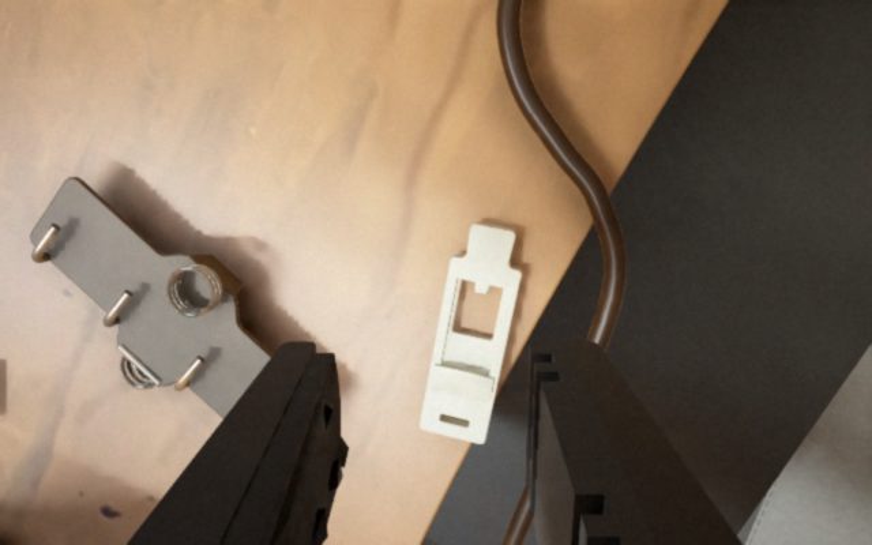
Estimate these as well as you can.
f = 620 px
Query: Need the left-right offset of the dark brown wire wrt the fingertips.
Result: 27 millimetres right
Query: Before approaching pixel column 867, row 6, how far must I move horizontally and vertically to be lined up?
Result: 222 millimetres right, 70 millimetres up
Query: Estimate the left/right move needed to align the gripper with the grey metal bracket.
Result: 52 millimetres left
Query: How far are the fingers' ends from pixel column 549, row 331?
Result: approx. 337 millimetres
Query: Looking at the wrist feed, should the fingers be moved up or down to point at pixel column 32, row 462?
Result: down
Query: Lateral offset direction of pixel column 32, row 462 relative to the TCP: left or right?
Result: left
Query: How far does the arm still need to advance before the fingertips are even with the dark brown wire?
Result: approx. 36 millimetres
